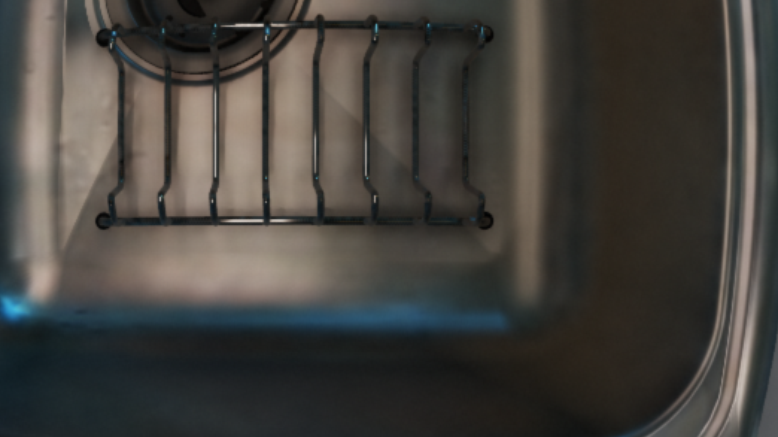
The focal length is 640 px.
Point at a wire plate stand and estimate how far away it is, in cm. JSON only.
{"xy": [102, 39], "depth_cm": 31.2}
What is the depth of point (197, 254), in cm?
33.3
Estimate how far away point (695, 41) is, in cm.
20.8
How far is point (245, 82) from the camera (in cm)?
32.4
